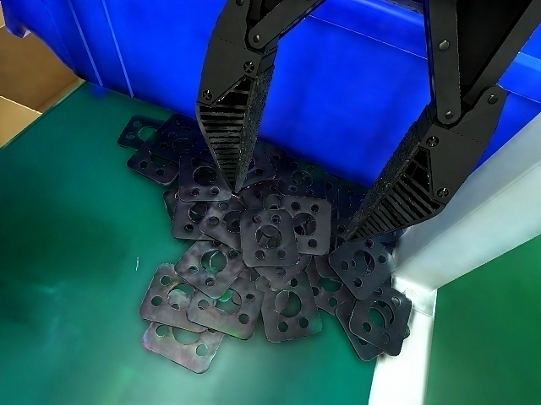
Check: the spot at pixel (x=210, y=55) nearer than 27 centimetres to camera?
Answer: Yes.
Of the dark grey face plate at (x=246, y=288) and the spot at pixel (x=326, y=195), which is a longer way from the camera?
Answer: The spot at pixel (x=326, y=195).
Work out how far the spot at pixel (x=301, y=94) is from the camera's viewpoint. Round it. Don't use digits.
Answer: Thirty-one centimetres.
Could you check if the spot at pixel (x=224, y=49) is closer to the camera than 8 centimetres?
Answer: No.
What is the direct line distance between the spot at pixel (x=28, y=47) and the dark grey face plate at (x=246, y=288)? Round it. Don't use digits.
Answer: One hundred sixteen centimetres.
Give the depth of the spot at pixel (x=172, y=202) relative to the camera. Round it. Don't use digits.
Answer: Thirty-three centimetres.
what depth is the spot at pixel (x=334, y=80) at
Round it. Don't use digits.
Answer: Twenty-nine centimetres.
At what distance from the camera does the spot at pixel (x=28, y=47) appear? Round it. Don't use digits.
Answer: One hundred one centimetres.
